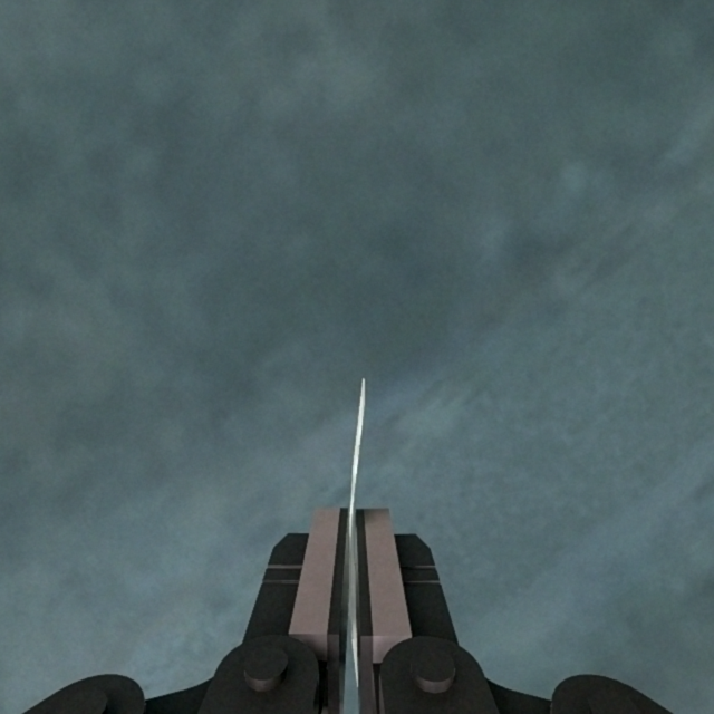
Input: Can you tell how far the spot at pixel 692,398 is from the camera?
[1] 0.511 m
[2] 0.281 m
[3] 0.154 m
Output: [3]
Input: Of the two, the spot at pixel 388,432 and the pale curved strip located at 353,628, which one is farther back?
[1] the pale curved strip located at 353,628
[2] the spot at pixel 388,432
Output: [2]
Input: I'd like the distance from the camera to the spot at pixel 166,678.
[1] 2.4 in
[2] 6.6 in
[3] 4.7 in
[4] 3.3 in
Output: [2]
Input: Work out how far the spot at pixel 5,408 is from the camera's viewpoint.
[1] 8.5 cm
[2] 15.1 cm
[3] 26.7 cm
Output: [2]
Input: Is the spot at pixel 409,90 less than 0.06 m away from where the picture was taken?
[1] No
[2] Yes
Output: [1]
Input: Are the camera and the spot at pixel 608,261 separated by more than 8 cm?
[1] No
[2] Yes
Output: [2]
